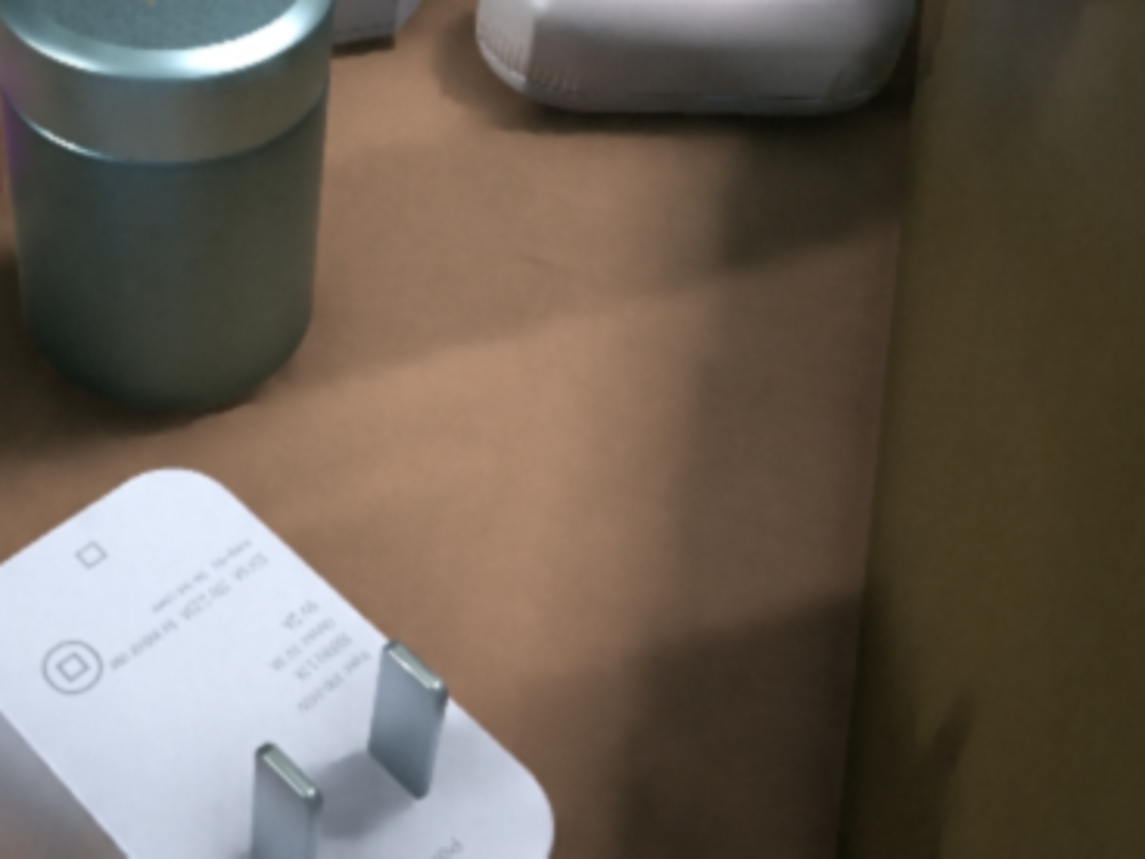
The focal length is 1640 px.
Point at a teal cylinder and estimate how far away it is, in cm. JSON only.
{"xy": [188, 262], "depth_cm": 21.3}
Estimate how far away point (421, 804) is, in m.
0.132
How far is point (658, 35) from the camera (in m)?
0.277
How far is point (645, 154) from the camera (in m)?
0.285
